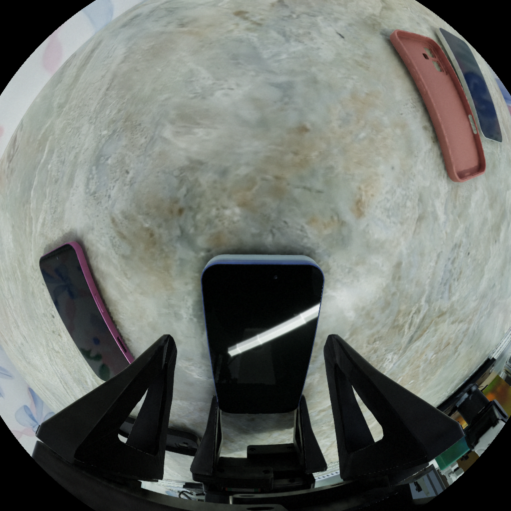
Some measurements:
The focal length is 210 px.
(1) The pink phone case located at 450,130 relative to the end effector axis, up/down, as seen from the wrist camera, in cm?
Solution: up: 14
(2) Measure the sideways offset of the pink phone case located at 450,130 from the jaws. Give it in cm.
Solution: right: 18
(3) hand lined up w/ the phone located at 274,344 to within 5 centimetres? (yes/no)
Solution: yes
